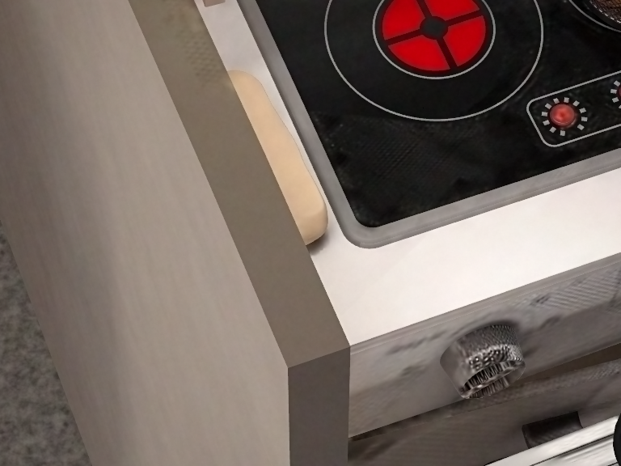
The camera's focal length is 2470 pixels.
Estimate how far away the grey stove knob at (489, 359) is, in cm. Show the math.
Real size ≈ 3.7 cm
Opposite edges: (450, 379), (519, 344)
Size in pixels = sqrt((519 - 450)^2 + (379 - 344)^2) = 77 px
Distance = focal length * real size / size in pixels = 2470 * 3.7 / 77 = 118.7 cm
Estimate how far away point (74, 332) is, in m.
1.69
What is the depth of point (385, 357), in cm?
117.4
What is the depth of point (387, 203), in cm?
116.6
